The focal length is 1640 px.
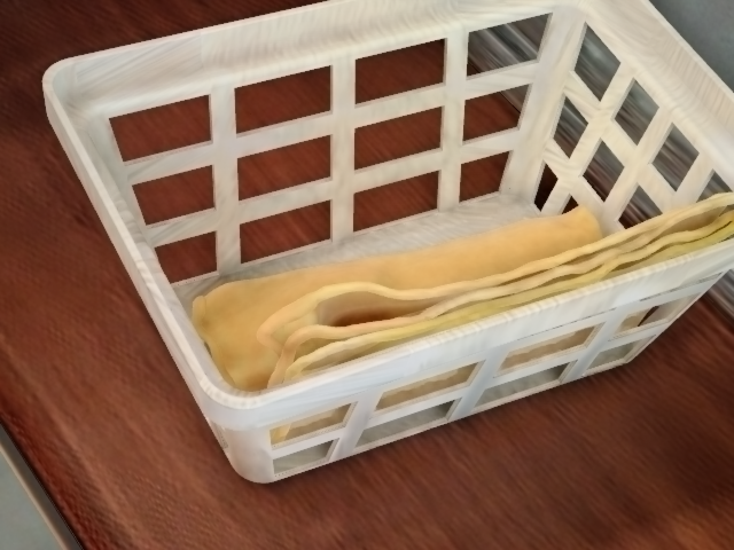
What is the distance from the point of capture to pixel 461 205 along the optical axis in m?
0.429

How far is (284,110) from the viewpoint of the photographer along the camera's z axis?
449mm

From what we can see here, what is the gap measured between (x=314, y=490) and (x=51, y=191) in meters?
0.111

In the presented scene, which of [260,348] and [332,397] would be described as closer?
[332,397]

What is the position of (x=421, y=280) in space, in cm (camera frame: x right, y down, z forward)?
(1.3, 0.1, 39.5)

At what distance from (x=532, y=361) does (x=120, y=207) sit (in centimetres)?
10.0

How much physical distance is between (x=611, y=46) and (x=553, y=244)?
5.1 cm

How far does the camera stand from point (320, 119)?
0.391m

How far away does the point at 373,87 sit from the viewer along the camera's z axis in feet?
1.508

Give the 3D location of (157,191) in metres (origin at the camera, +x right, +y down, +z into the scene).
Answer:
(-0.054, -0.022, 0.423)

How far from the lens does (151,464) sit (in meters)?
0.367

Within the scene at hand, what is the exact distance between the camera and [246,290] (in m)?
0.388

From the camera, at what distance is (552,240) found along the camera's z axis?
1.296 ft

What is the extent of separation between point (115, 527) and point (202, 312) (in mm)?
55

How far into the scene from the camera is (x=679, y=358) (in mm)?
406

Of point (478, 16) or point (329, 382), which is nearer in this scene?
point (329, 382)

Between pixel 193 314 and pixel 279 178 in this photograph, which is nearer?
pixel 193 314

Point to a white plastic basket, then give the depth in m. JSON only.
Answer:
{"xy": [643, 60], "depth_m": 0.393}
